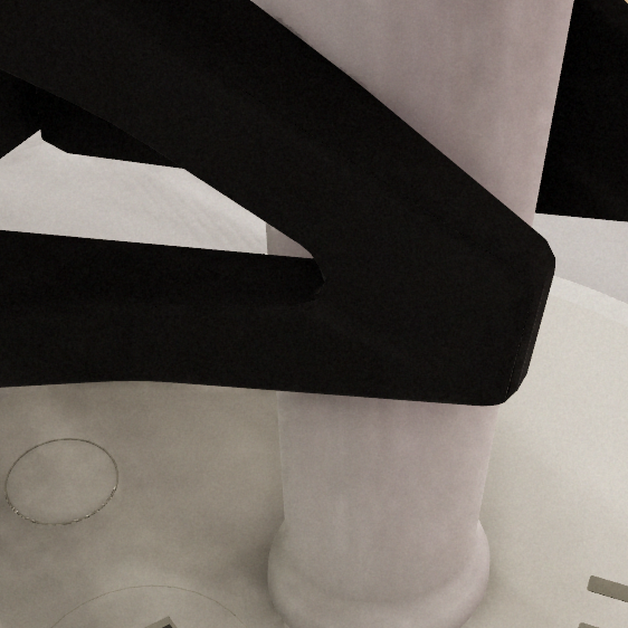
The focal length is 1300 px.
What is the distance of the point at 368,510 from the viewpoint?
12.0cm

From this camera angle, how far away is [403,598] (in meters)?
0.131

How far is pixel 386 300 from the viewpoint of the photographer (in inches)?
3.59

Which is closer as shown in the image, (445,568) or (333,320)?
(333,320)

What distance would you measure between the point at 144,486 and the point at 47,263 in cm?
4.8

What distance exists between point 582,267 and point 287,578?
11.1cm

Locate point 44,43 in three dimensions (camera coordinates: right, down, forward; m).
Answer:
(-0.018, -0.018, 0.087)

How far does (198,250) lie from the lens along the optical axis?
10.6 centimetres

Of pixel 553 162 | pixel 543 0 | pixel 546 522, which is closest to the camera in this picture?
pixel 543 0

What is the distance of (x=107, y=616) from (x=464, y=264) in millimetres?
71

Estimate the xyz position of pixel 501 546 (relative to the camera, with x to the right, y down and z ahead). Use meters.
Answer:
(0.021, 0.026, 0.145)

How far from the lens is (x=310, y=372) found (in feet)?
0.326

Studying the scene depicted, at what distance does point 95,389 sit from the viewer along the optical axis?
16.3cm

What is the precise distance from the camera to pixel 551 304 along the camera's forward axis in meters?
0.175

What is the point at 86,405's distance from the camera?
161 millimetres

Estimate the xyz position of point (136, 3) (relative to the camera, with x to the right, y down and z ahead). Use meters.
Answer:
(-0.011, -0.020, 0.084)

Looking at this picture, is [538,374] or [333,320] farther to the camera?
[538,374]

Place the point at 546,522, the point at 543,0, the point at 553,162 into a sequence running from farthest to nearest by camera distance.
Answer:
the point at 546,522 → the point at 553,162 → the point at 543,0

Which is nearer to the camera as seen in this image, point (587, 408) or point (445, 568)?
point (445, 568)

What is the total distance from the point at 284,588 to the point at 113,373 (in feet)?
0.128

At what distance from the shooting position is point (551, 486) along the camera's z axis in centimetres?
15.2

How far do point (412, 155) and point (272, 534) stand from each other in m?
0.071
